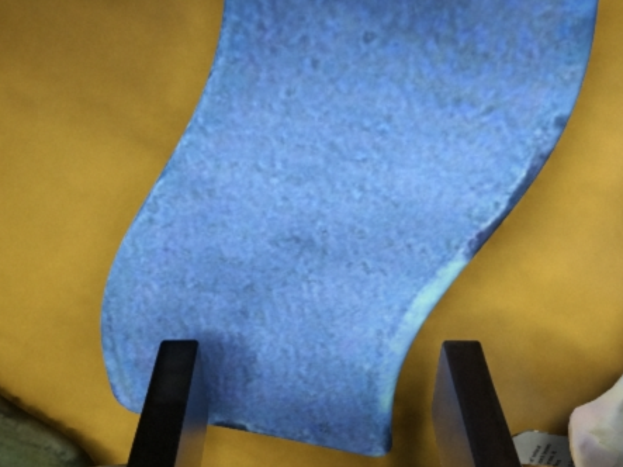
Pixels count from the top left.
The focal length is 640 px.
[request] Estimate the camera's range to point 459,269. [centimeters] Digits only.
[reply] 12.2
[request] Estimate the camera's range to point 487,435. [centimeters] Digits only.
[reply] 10.1
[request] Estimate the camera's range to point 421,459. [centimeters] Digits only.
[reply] 16.9
